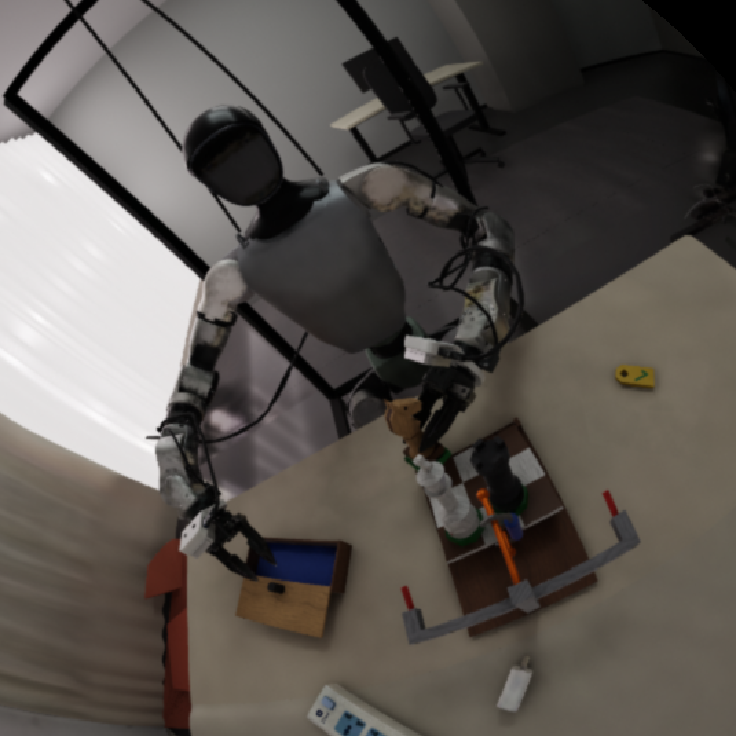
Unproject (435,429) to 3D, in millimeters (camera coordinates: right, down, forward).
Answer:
(79, 70, 421)

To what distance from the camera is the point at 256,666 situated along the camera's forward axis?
0.41m

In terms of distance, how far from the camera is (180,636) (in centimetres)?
129.9

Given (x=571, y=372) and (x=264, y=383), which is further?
(x=264, y=383)

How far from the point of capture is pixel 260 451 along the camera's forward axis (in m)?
1.89

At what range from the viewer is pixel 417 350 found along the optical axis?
40.2 centimetres

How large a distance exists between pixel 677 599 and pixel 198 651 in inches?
28.67

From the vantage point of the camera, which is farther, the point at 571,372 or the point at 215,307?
the point at 215,307

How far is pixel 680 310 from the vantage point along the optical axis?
0.44m

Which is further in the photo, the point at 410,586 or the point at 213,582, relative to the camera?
the point at 213,582

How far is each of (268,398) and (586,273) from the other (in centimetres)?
187.5

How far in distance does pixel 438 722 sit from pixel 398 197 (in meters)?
0.68

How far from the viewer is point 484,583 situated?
0.36 m

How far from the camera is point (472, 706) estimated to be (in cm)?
27.4

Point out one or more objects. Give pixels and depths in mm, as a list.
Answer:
- knight (405, 418): 411 mm
- king (453, 509): 355 mm
- rook (501, 480): 341 mm

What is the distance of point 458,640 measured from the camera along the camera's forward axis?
1.104 feet

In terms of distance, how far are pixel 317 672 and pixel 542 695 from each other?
0.981 ft

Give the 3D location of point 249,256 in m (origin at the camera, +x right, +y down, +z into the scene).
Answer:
(-0.168, -0.169, 0.510)
